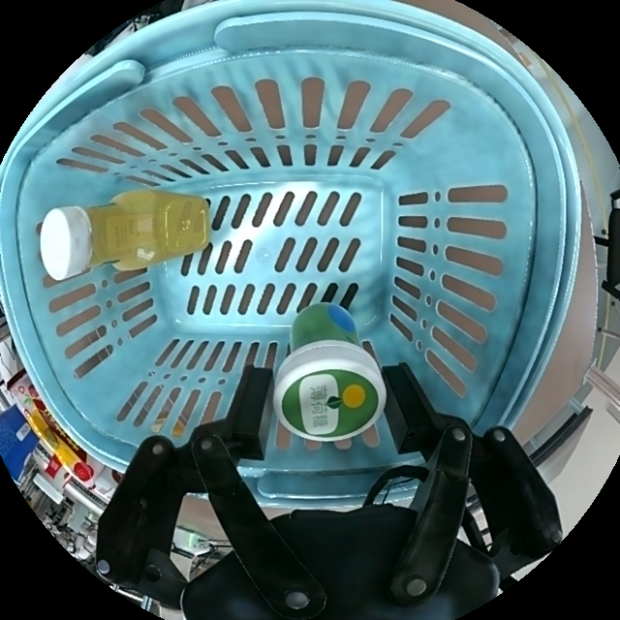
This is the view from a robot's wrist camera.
Prompt: Does the green bottle at 326,347 measure wider than 3 inches across?
Response: nope

